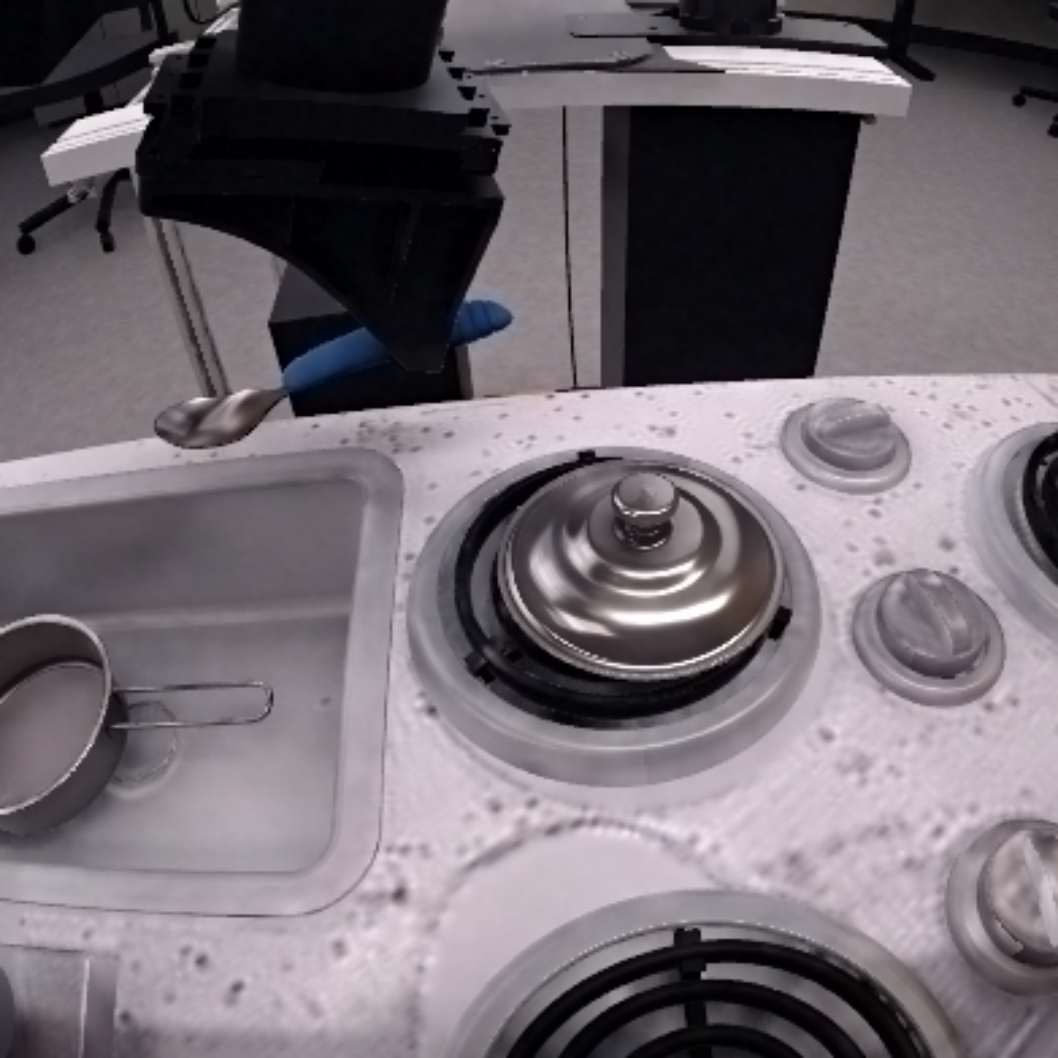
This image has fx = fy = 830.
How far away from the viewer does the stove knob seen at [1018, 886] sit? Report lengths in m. Around 0.193m.
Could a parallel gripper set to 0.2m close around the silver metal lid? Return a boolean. True
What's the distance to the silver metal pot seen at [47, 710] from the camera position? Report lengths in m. Around 0.296m.
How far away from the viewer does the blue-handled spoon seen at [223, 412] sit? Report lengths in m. Around 0.277m.
